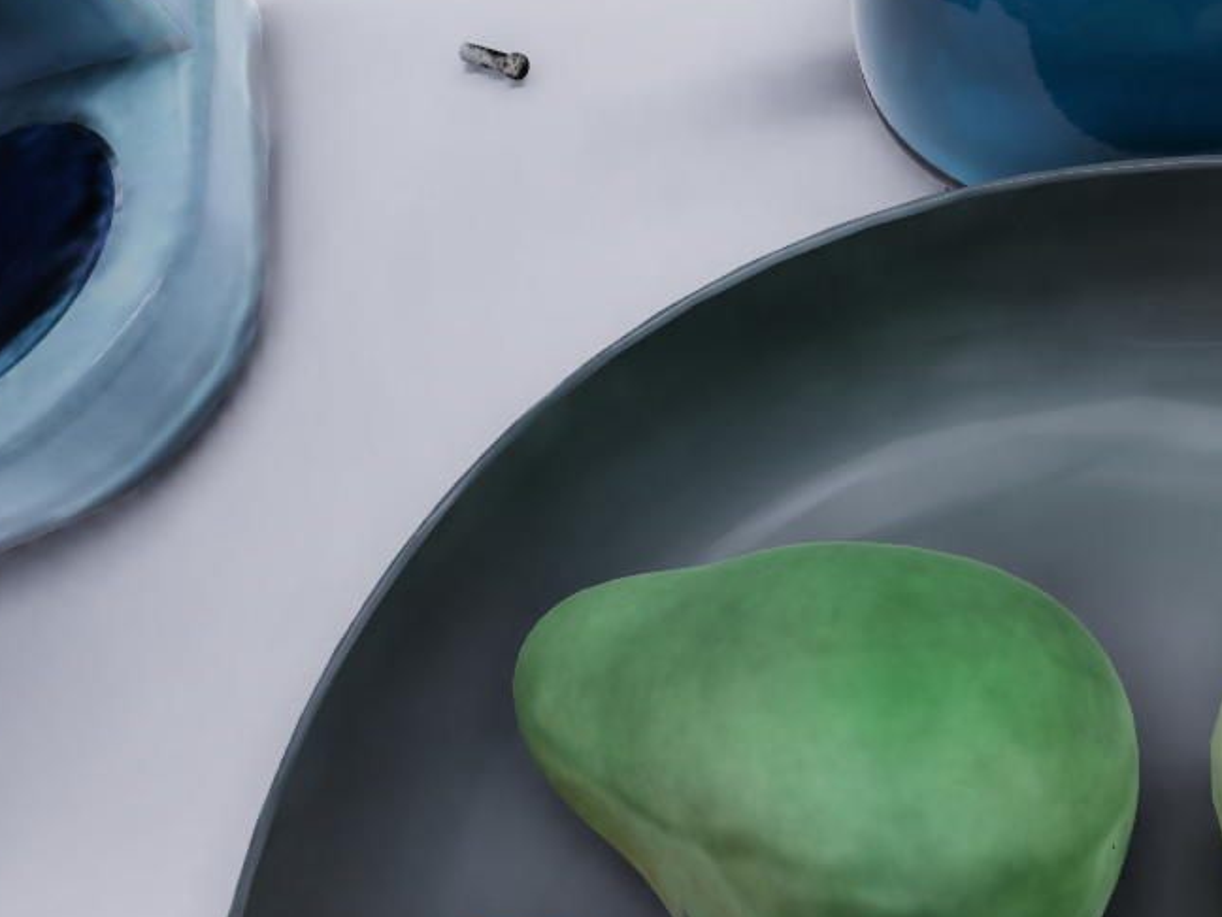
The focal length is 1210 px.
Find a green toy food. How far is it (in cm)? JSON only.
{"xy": [870, 902], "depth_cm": 12.9}
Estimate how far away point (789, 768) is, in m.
0.133
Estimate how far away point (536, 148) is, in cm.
29.0
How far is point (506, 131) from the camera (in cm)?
29.7
